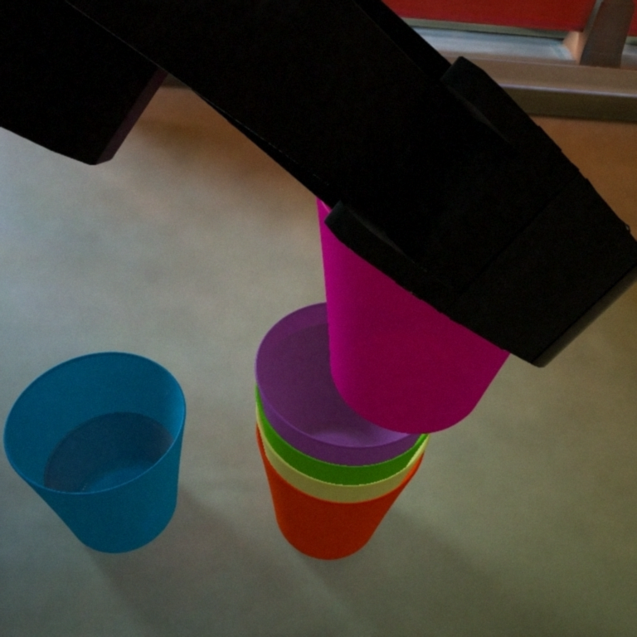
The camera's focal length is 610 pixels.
Q: What's the z-distance of the orange plastic cup at (x=328, y=522) from the camera?
A: 0.274 m
Q: What's the z-distance of pixel (x=523, y=263) from the camera?
A: 0.088 m
Q: Where along the depth axis is the blue plastic cup at (x=111, y=423), counting from the camera?
A: 0.323 m
Q: what depth is pixel (x=436, y=200) at
A: 0.081 m
Q: Checking: how far is pixel (x=362, y=26) from my camera right now?
A: 0.066 m
Q: Work out how much farther pixel (x=505, y=318) lies from the camera than pixel (x=285, y=148) does.
A: 0.023 m
